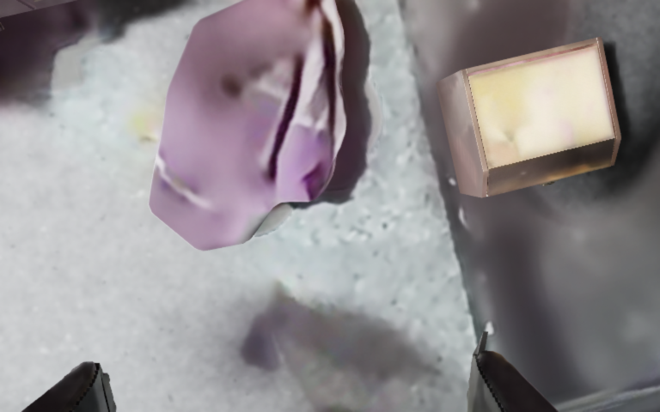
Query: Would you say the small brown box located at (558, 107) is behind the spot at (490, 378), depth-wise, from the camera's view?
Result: yes
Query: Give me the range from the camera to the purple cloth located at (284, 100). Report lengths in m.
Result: Depth: 0.473 m.
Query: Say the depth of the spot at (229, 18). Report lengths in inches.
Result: The camera is 19.3 in from the spot at (229, 18).
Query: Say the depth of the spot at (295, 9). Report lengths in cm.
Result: That's 48.6 cm.
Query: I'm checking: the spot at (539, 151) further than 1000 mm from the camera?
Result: no
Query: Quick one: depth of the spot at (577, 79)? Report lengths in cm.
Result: Looks like 48.1 cm.
